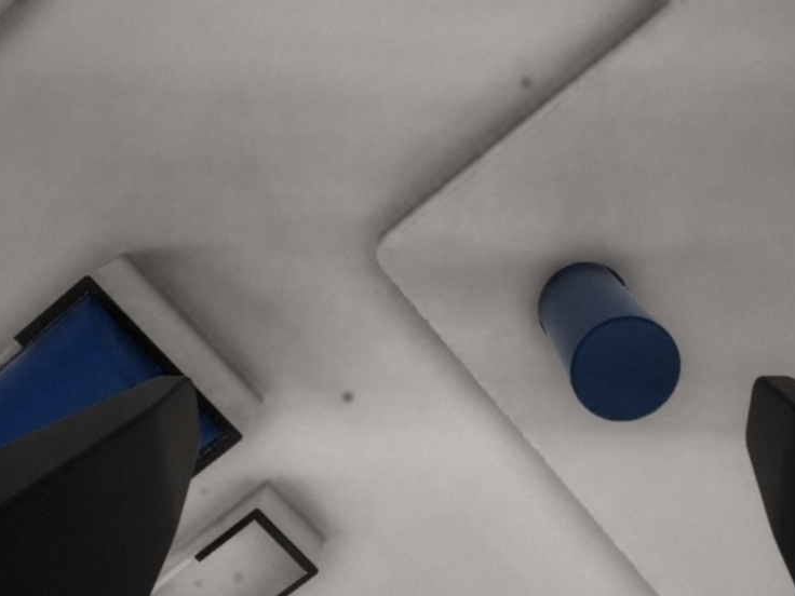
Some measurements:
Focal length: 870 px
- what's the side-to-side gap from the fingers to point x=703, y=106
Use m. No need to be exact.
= right by 0.04
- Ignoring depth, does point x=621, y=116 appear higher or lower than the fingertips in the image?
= higher
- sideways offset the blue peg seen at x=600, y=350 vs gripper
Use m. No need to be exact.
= right by 0.02
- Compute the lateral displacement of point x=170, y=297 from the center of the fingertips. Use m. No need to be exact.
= left by 0.06
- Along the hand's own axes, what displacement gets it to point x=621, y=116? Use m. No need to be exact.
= right by 0.03, up by 0.03, forward by 0.05
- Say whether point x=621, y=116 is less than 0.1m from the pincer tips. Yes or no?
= yes
